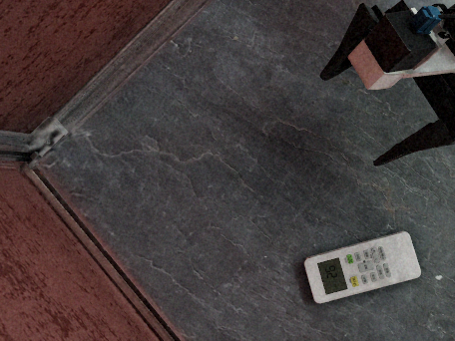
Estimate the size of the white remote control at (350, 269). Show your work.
True size: about 12.8 cm
Edges: (308, 281), (415, 253)
Size in pixels = sqrt((415 - 308)^2 + (281 - 253)^2) = 111 px
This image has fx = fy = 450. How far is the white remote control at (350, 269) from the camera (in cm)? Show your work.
Depth = focal length * true size / size in pixels = 450 * 12.8 / 111 = 51.9 cm
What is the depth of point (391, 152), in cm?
38.6
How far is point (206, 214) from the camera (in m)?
0.564
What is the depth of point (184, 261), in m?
0.562
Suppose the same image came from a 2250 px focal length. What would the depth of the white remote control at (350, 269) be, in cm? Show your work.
Depth = focal length * true size / size in pixels = 2250 * 12.8 / 111 = 259.5 cm
